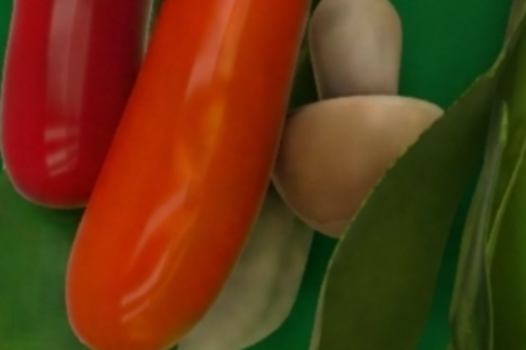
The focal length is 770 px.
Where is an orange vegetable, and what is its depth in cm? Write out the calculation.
Location: (159, 231)
Endpoints: (67, 268), (199, 321)
Span in pixels = sqrt((199 - 67)^2 + (321 - 268)^2) = 142 px
Physical span: about 3.3 cm
Distance from the camera = focal length * physical span / span in pixels = 770 * 3.3 / 142 = 17.9 cm
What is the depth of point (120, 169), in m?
0.18
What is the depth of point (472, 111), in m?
0.18
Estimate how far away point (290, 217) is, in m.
0.23
